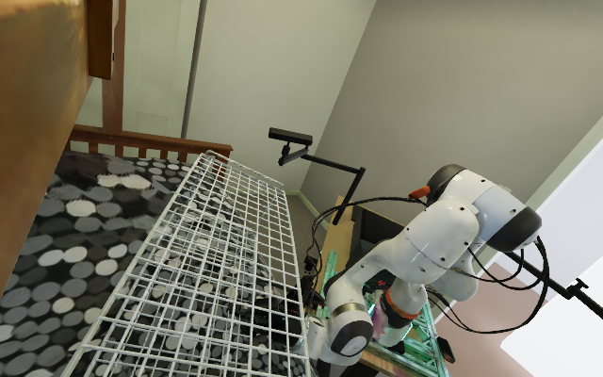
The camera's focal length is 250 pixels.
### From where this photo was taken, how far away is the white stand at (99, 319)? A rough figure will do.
roughly 25 cm

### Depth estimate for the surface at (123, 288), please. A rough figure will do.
roughly 74 cm

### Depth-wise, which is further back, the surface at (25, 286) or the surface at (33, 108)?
the surface at (25, 286)

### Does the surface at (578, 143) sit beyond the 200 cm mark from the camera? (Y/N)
N

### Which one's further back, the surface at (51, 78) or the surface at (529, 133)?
the surface at (529, 133)

